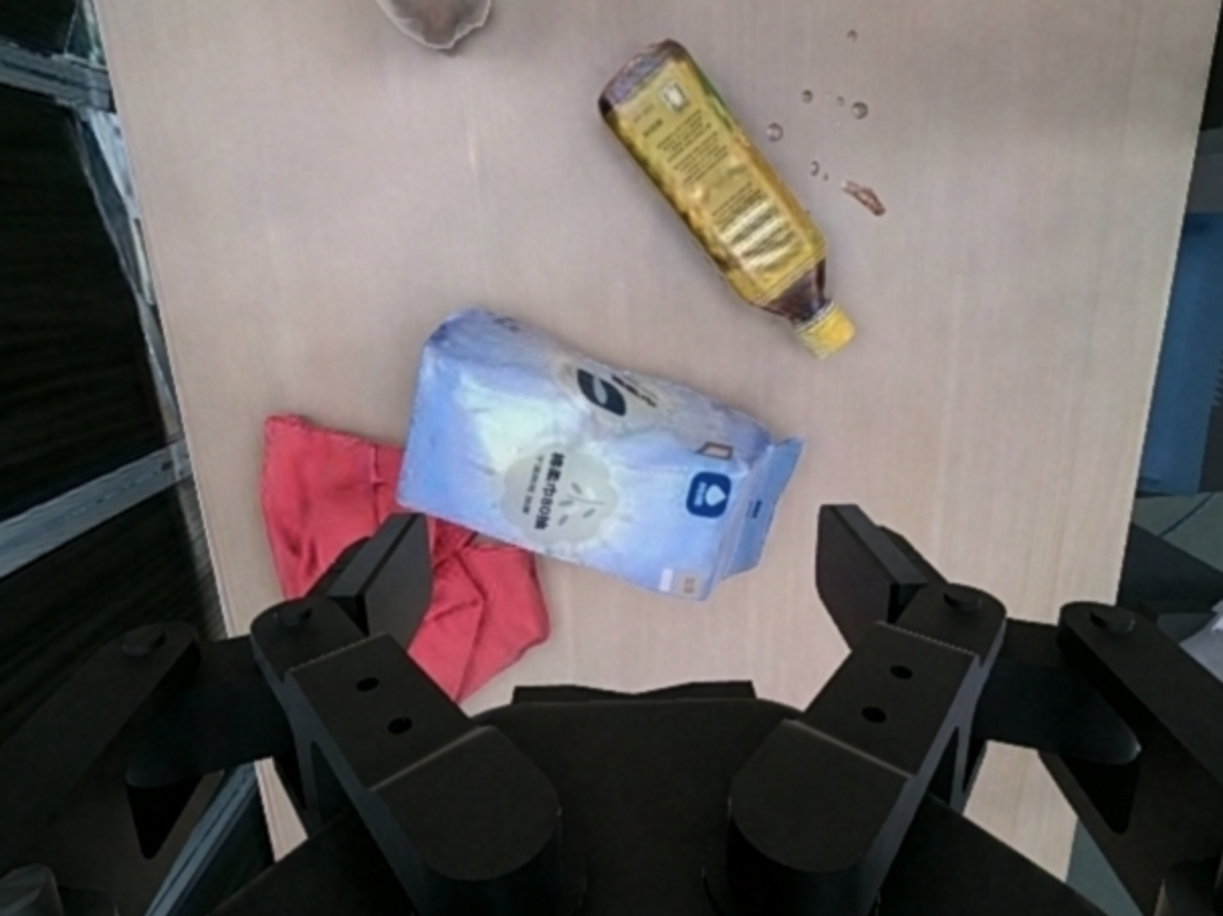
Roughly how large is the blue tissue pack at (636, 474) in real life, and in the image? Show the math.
Real span ≈ 24.4 cm
Edges: (413, 397), (770, 521)
Span in pixels = √((770 − 413)² + (521 − 397)²) = 378 px
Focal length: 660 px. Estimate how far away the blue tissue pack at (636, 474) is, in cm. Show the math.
Depth = focal length × real span / span in pixels = 660 × 24.4 / 378 = 42.6 cm
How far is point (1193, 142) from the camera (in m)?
0.430
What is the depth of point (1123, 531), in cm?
50.1
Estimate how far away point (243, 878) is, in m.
0.860
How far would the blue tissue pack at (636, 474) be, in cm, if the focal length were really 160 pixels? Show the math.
Depth = focal length × real span / span in pixels = 160 × 24.4 / 378 = 10.3 cm
